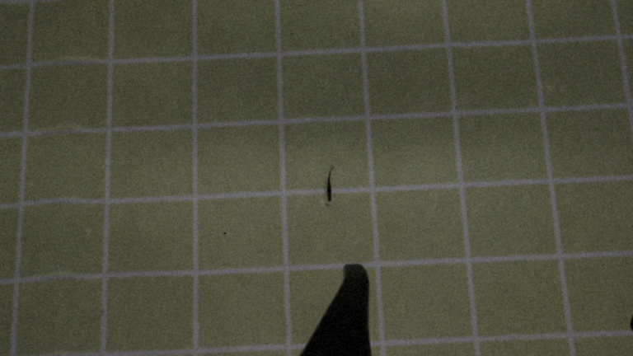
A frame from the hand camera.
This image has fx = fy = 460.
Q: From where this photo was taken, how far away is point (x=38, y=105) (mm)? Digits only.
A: 254
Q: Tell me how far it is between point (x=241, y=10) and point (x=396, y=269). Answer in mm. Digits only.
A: 168
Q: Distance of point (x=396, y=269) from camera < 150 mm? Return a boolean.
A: False
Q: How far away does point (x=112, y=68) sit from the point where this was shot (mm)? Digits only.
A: 257
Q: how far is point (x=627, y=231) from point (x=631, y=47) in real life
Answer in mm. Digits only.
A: 102
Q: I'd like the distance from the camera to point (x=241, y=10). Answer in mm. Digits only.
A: 261
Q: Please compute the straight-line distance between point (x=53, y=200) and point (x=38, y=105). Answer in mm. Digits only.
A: 55
